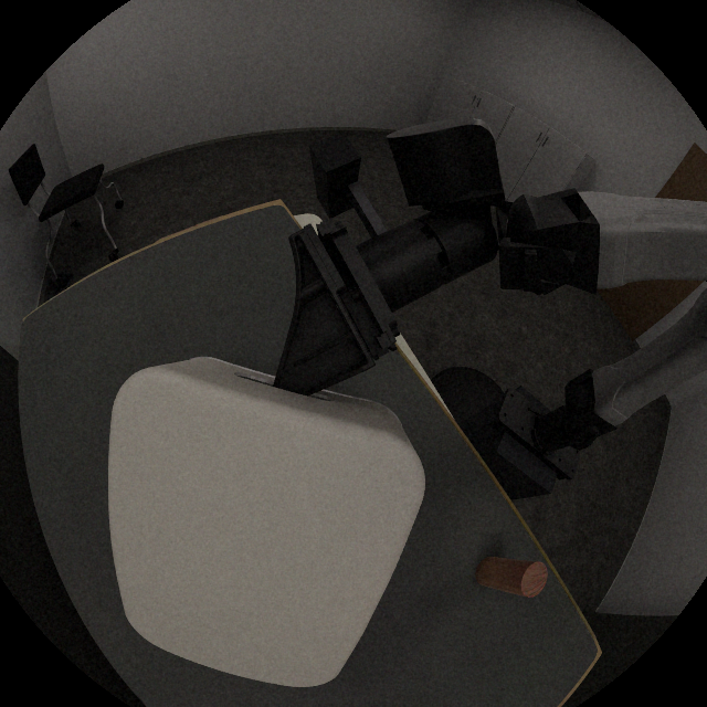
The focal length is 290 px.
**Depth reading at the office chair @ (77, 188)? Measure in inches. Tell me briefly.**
36.4 inches, roughly.

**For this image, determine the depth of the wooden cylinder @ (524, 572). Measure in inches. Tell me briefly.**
Estimated at 8.2 inches.

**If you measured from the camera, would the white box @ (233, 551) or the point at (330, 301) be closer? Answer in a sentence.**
The white box @ (233, 551) is closer.

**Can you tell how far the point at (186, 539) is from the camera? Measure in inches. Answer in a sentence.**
The point at (186, 539) sits about 5.0 inches away.

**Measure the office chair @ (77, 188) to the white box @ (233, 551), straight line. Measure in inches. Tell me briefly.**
Just about 80.8 inches.

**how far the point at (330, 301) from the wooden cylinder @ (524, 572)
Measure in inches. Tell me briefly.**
Roughly 13.3 inches.

